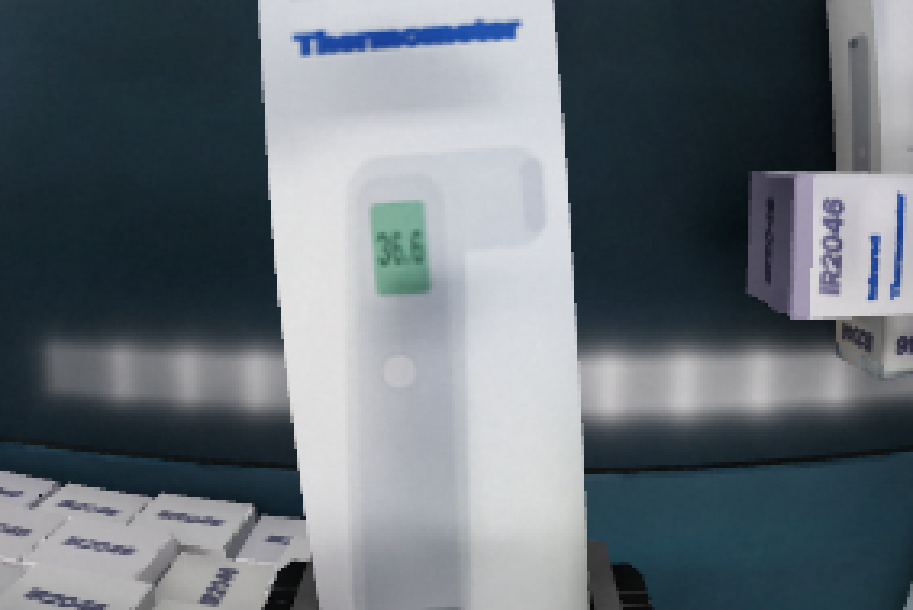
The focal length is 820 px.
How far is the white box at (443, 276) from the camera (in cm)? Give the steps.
Actual size ≈ 4.7 cm
Endpoints: (277, 288), (570, 267)
Size in the image = √((570 − 277)² + (288 − 267)²) = 294 px
Distance from the camera = focal length × actual size / size in the image = 820 × 4.7 / 294 = 13.1 cm
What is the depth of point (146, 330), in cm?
35.1
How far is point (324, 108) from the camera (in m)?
0.13
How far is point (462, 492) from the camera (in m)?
0.13
